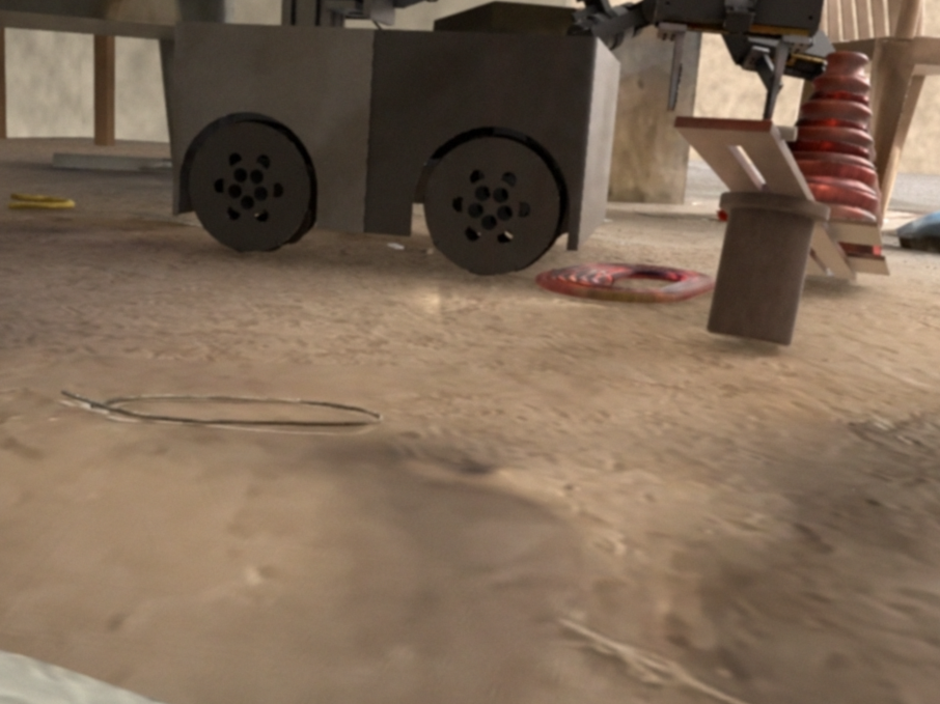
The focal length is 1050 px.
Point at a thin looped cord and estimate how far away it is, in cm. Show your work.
Pixel: (134, 414)
Edges: (90, 405), (380, 415)
Span in pixels = √((380 − 90)² + (415 − 405)²) = 290 px
True span ≈ 20.0 cm
Distance from the camera = focal length × true span / span in pixels = 1050 × 20.0 / 290 = 72.4 cm
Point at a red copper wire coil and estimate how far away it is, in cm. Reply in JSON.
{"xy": [588, 279], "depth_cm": 139.3}
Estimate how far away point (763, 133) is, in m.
0.774
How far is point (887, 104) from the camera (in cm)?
238.0
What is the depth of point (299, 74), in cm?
140.4
